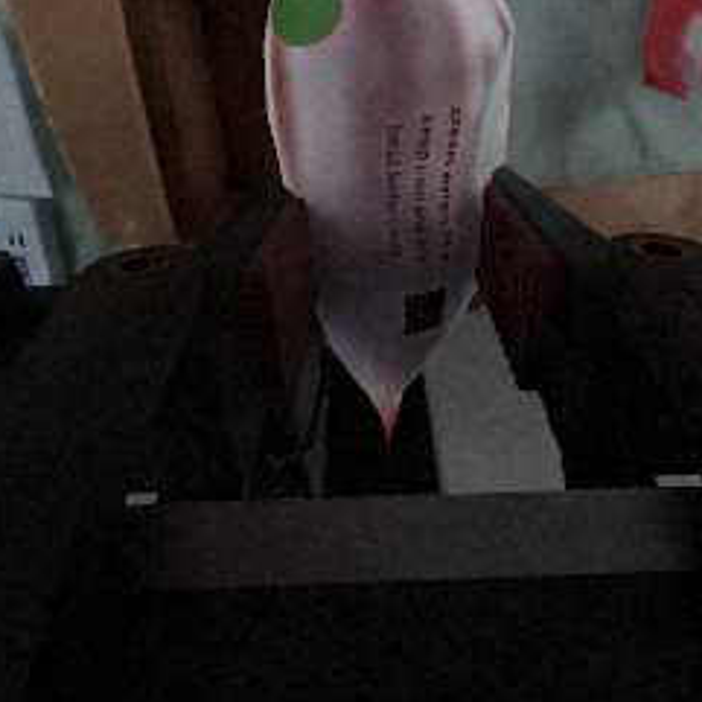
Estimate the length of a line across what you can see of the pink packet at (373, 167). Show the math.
True span ≈ 4.6 cm
Edge pixels: (279, 167), (498, 167)
Span in pixels = 498 - 279 = 219 px
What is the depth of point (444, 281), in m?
0.096
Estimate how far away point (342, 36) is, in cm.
7.0
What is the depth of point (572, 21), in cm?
38.0
